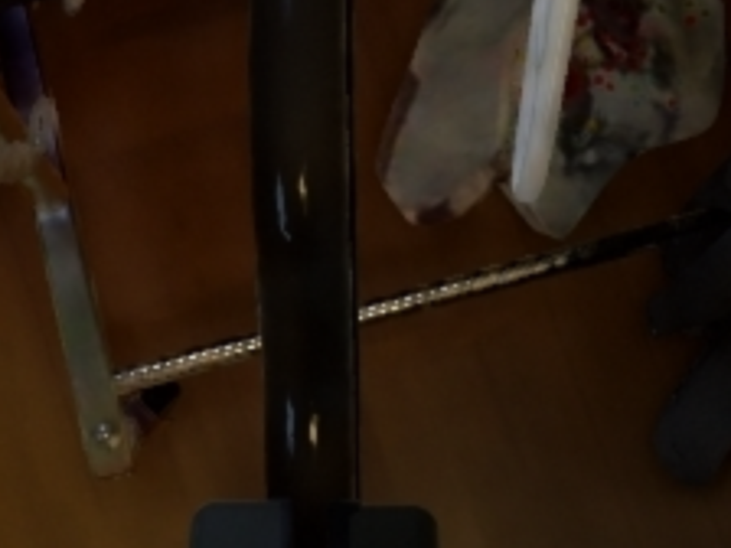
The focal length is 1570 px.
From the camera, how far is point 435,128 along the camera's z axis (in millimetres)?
1067

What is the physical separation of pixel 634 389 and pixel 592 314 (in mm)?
60

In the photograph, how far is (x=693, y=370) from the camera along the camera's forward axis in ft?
3.547

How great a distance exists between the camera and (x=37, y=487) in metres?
1.072

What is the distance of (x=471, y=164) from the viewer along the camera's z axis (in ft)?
3.449

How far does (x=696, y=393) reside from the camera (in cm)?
106.8

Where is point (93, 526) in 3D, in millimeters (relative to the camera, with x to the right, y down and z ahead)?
(-188, 174, 1068)

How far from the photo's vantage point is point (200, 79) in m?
1.127

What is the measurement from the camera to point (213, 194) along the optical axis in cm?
111.2

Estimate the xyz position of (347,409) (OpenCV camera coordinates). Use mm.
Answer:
(-1, 10, 112)

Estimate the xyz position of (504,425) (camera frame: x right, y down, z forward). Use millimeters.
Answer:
(97, 106, 1088)

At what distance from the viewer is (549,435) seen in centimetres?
108.7

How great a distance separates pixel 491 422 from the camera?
1.088 meters
